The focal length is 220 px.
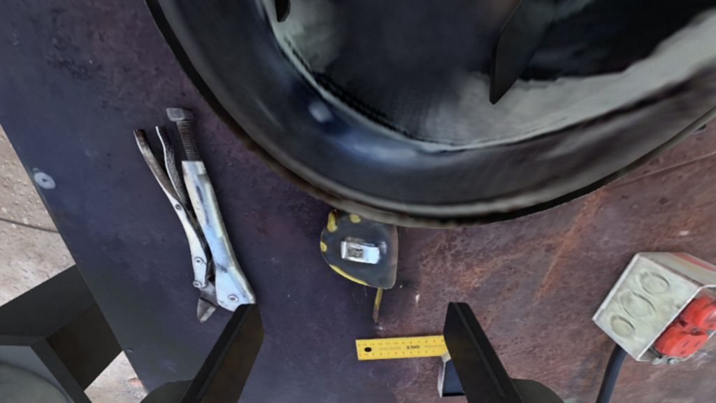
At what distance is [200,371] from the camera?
0.213 feet

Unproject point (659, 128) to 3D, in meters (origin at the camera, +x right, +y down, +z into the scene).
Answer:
(0.093, -0.023, 0.067)

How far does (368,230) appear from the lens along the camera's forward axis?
0.587ft

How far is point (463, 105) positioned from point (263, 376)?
40.7 cm

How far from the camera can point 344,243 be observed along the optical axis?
179 millimetres

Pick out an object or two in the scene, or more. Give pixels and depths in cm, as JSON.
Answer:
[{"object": "white outlet box", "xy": [649, 321], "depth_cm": 21.6}, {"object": "tape measure", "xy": [350, 236], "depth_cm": 18.1}, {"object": "black cable", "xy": [619, 357], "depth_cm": 26.7}, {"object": "locking pliers", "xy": [200, 209], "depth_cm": 18.8}]

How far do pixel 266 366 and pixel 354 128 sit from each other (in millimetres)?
338

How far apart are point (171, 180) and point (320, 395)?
1.177 ft

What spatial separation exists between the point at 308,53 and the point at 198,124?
108mm

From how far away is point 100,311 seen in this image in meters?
0.380

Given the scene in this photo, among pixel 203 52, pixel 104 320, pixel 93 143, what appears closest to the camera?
pixel 203 52

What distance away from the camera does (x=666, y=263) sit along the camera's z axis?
211 millimetres

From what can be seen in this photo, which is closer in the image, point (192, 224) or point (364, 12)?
point (364, 12)

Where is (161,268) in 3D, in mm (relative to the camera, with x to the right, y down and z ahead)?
(-208, 71, 232)

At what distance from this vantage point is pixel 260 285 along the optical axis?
243 millimetres

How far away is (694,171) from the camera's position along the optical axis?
0.642 feet

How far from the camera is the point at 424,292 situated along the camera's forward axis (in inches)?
9.83

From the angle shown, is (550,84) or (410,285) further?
(410,285)
